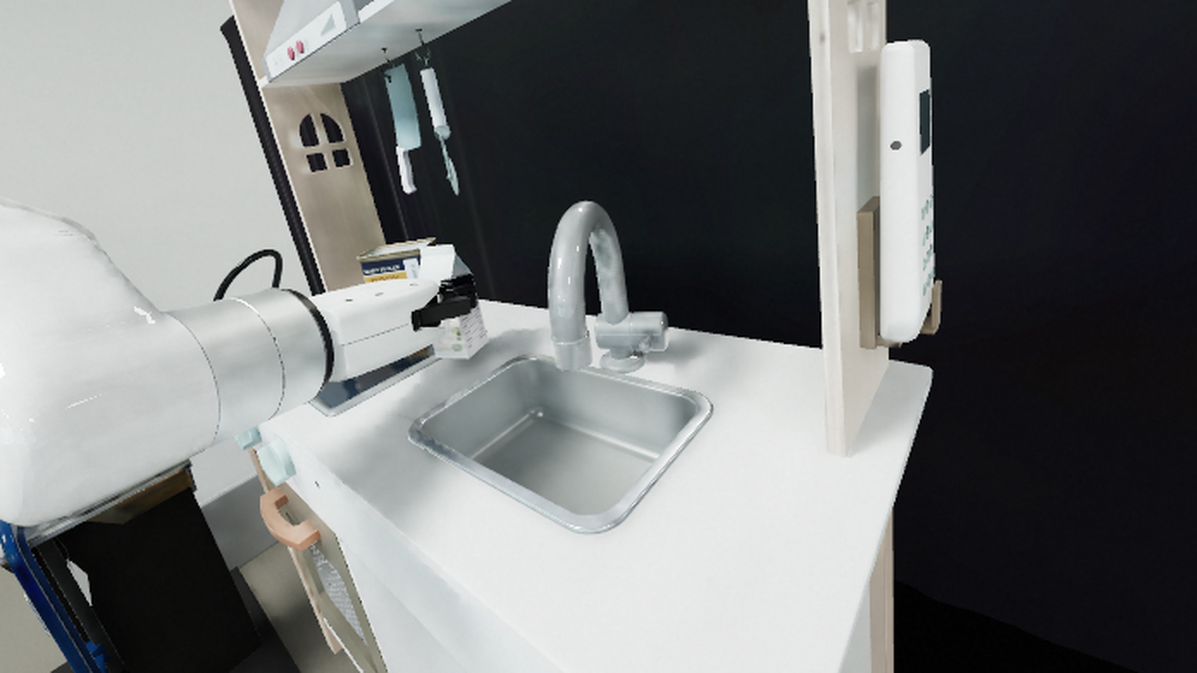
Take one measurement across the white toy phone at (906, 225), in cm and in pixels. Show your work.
Actual span ~ 14.3 cm
Endpoints: (906, 41), (906, 342)
Span in pixels = 342 - 41 = 301 px
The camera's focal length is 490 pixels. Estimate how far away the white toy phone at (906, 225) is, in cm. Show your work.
Distance from the camera = focal length * actual span / span in pixels = 490 * 14.3 / 301 = 23.3 cm
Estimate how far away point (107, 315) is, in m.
0.217
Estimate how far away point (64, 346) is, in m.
0.199
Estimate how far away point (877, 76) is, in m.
0.268
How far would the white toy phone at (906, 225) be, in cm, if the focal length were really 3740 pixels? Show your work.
Distance from the camera = focal length * actual span / span in pixels = 3740 * 14.3 / 301 = 177.7 cm
